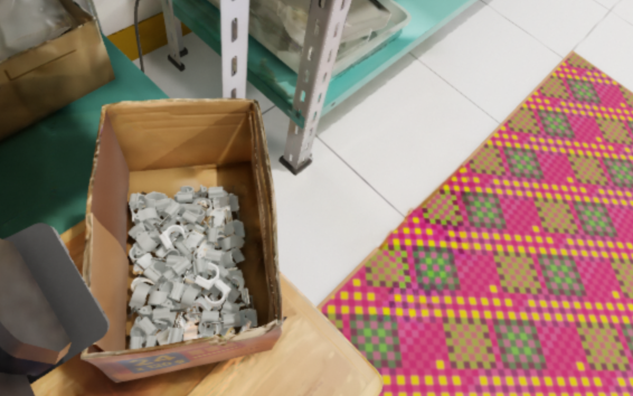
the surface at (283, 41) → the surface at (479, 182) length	54.4 cm
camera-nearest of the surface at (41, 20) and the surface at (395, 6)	the surface at (41, 20)
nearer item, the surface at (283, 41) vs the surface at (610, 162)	the surface at (283, 41)
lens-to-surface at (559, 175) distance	101.9 cm
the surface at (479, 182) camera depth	97.0 cm
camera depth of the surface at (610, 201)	100.6 cm
